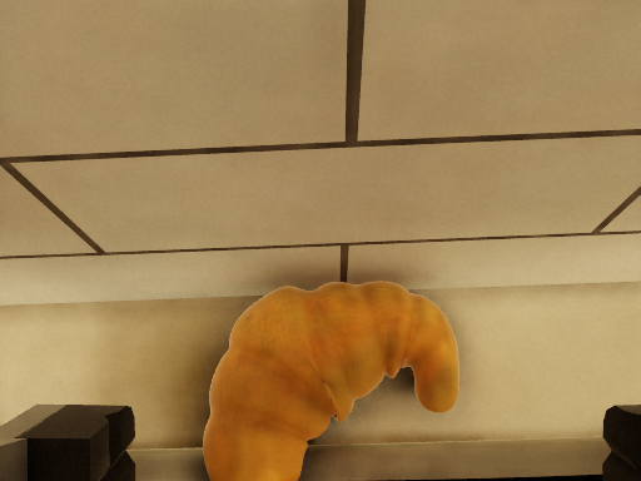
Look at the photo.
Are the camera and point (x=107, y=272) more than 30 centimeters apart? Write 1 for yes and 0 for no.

0

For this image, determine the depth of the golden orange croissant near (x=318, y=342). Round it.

About 12 centimeters.

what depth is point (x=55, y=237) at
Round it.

About 10 centimeters.

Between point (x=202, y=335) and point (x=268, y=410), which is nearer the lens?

Point (x=268, y=410).

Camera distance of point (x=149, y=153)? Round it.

About 8 centimeters.

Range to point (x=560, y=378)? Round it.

About 13 centimeters.

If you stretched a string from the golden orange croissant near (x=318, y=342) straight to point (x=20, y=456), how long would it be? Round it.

About 6 centimeters.

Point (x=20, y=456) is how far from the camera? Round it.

About 7 centimeters.

